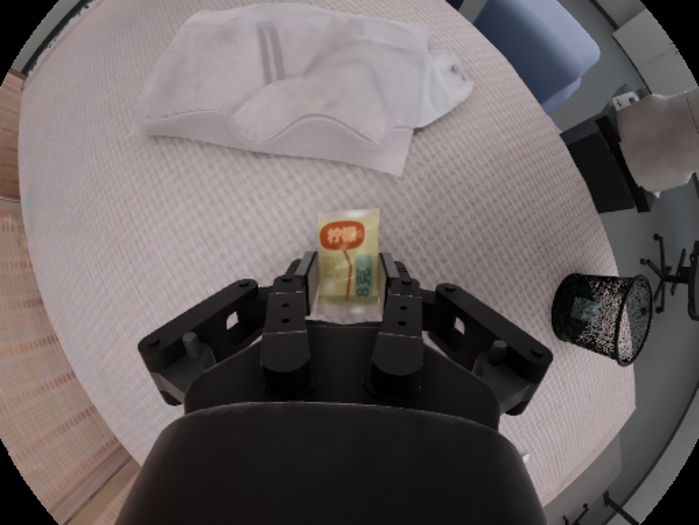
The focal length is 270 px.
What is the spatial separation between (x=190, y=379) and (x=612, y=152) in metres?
0.53

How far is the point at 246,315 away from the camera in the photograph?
108mm

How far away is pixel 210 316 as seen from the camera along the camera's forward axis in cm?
8.5

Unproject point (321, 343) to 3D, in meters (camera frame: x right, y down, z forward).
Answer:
(-0.008, 0.024, 0.077)

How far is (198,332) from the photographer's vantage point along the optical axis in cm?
8.0

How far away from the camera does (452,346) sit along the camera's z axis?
0.335 feet

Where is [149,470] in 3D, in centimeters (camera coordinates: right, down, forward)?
(-2.5, 2.6, 2.0)

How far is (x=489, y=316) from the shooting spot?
0.09 metres

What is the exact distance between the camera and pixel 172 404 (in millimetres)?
70

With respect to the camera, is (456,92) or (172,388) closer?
(172,388)

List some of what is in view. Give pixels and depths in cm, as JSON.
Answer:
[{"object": "black mesh pen holder", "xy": [561, 294], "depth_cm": 23.1}, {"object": "yellow candy packet", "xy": [348, 244], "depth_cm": 15.8}, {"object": "white bag", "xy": [306, 41], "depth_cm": 16.7}]

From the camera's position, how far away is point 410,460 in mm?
21

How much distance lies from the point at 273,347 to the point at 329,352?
0.02 metres

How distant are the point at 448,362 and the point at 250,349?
5.7 centimetres

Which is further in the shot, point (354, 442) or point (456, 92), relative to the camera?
point (456, 92)

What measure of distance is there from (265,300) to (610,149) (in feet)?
1.63

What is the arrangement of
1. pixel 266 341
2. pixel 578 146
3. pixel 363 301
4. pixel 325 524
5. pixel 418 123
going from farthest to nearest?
pixel 578 146
pixel 418 123
pixel 363 301
pixel 266 341
pixel 325 524

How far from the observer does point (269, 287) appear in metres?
0.12
